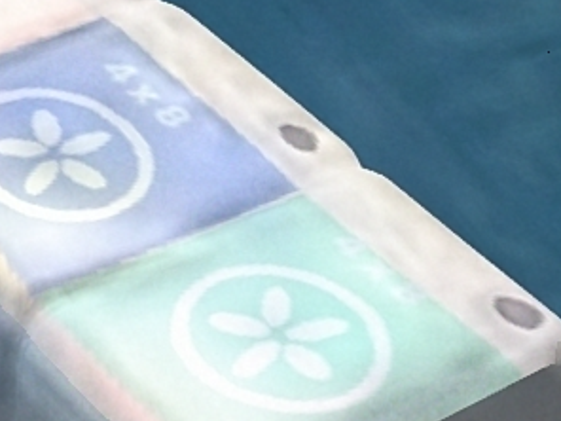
Quick one: depth of point (25, 336) (inches)? Roughly is fine.
23

distance from camera to point (469, 228) (inches)? Roughly is fine.
26

Depth ordering question: point (470, 143) in front of point (90, 366) relative to the camera?
No

What's the distance from my viewpoint to point (503, 277) (inches)? Roughly is fine.
23

Let me know the depth of point (402, 264). Answer in inches. Roughly is fine.
23

